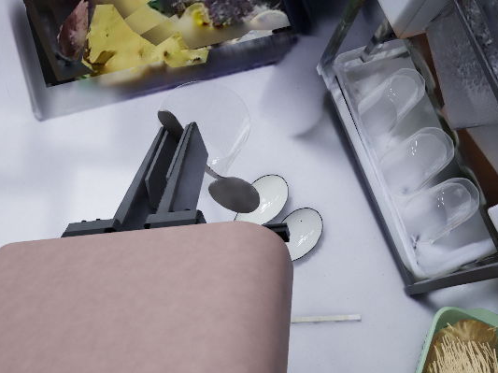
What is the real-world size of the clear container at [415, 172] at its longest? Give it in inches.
~3.2 inches
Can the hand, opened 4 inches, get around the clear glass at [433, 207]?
yes
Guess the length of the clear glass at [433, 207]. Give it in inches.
~3.4 inches
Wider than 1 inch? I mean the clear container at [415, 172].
yes
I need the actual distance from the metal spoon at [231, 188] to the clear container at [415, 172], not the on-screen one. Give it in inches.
~9.1 inches
